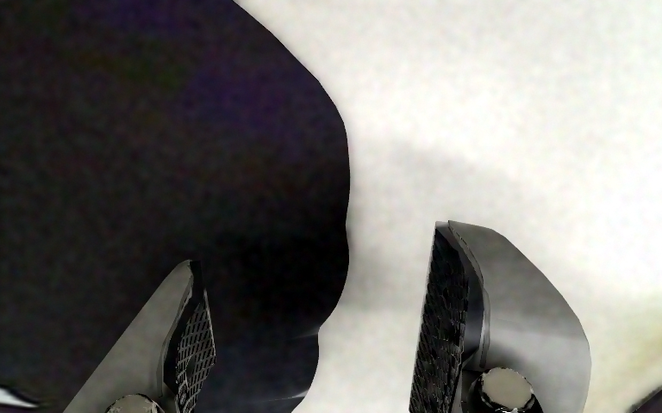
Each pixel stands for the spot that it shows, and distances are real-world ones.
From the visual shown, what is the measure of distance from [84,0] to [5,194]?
5.3 centimetres

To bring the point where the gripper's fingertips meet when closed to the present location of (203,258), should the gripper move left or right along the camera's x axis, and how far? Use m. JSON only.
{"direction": "left", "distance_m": 0.030}

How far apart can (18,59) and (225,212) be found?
0.05 meters

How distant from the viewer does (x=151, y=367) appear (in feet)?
0.31

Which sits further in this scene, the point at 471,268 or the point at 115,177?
the point at 115,177

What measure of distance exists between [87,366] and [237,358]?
0.05m

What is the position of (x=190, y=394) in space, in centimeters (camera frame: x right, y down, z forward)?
(-2.9, 3.9, 10.9)

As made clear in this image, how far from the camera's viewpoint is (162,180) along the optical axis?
0.12 m

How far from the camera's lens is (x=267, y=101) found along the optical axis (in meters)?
0.12

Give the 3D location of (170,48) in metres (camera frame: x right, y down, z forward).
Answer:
(-0.033, -0.032, 0.107)

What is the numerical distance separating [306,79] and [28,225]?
3.06 inches

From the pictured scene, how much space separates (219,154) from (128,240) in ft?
0.12

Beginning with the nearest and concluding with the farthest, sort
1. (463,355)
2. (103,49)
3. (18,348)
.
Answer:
(463,355) → (103,49) → (18,348)

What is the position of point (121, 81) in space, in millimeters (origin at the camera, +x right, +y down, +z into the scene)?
(-44, -26, 110)

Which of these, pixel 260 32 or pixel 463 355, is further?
pixel 260 32

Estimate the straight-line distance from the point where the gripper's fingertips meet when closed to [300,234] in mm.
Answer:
10

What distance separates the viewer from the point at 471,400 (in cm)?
7.8

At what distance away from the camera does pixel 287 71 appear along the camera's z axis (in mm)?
114

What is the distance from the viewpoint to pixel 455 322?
0.317 feet

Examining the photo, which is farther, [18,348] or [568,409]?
[18,348]

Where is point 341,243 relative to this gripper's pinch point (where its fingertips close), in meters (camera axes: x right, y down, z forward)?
(0.007, -0.005, 0.012)

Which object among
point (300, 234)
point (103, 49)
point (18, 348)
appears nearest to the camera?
point (103, 49)

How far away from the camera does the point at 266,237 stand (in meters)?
0.14

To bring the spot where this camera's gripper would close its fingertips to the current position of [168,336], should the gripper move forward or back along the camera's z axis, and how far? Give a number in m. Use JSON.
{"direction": "back", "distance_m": 0.031}

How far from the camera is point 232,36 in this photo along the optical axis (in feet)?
0.35

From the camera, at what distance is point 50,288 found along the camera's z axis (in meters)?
0.14
